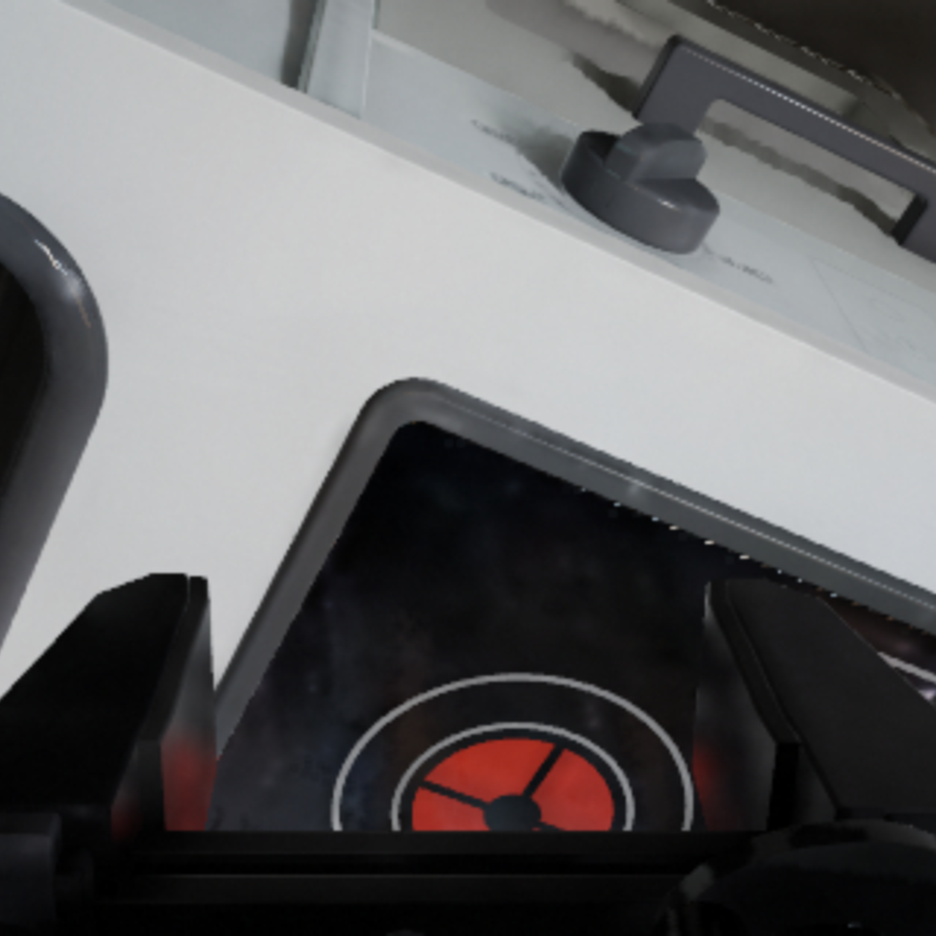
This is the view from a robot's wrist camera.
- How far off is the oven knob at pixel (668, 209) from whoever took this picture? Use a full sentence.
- The depth at the oven knob at pixel (668, 209) is 33.7 cm.
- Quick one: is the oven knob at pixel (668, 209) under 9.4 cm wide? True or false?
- true
